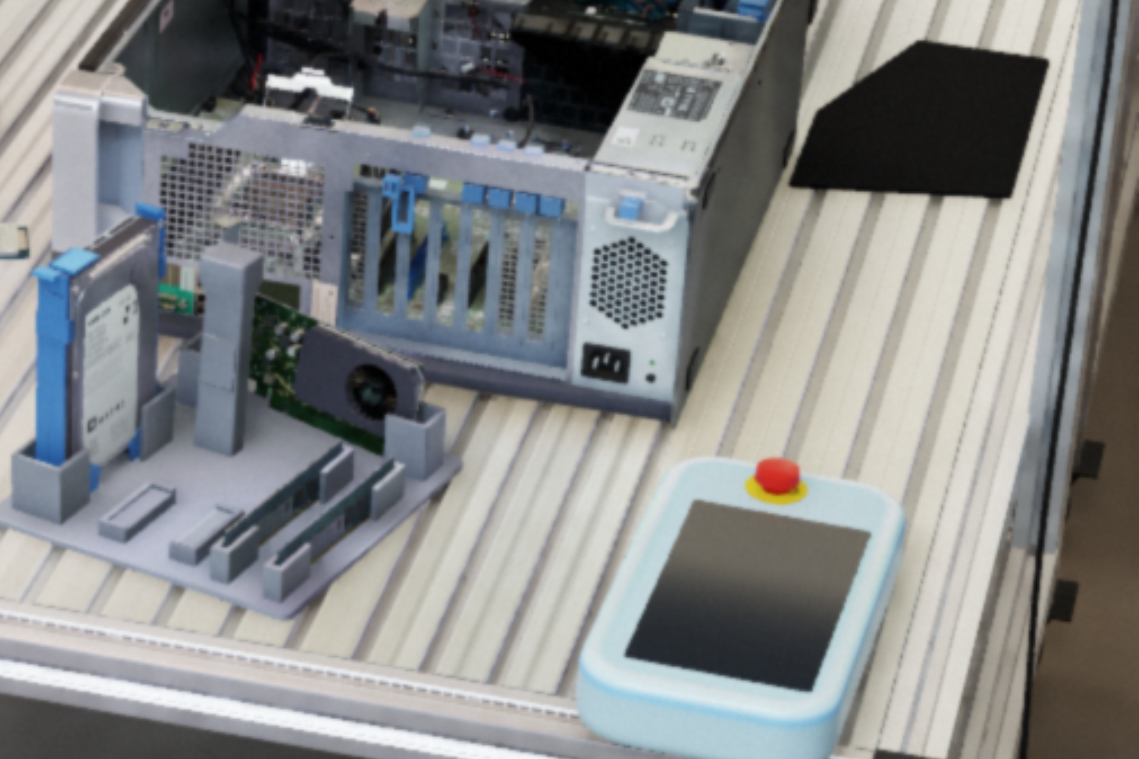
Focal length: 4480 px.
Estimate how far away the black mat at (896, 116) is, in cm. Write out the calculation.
Real span ≈ 15.7 cm
Edge pixels: (817, 112), (1032, 123)
Span in the image = √((1032 - 817)² + (123 - 112)²) = 215 px
Depth = focal length × real span / span in the image = 4480 × 15.7 / 215 = 327.1 cm
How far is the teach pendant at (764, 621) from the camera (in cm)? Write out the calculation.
Real span ≈ 15.4 cm
Edge pixels: (619, 569), (868, 659)
Span in the image = √((868 - 619)² + (659 - 569)²) = 265 px
Depth = focal length × real span / span in the image = 4480 × 15.4 / 265 = 260.3 cm
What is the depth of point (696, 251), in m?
2.796
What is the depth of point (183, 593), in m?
2.638
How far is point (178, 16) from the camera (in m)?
3.064
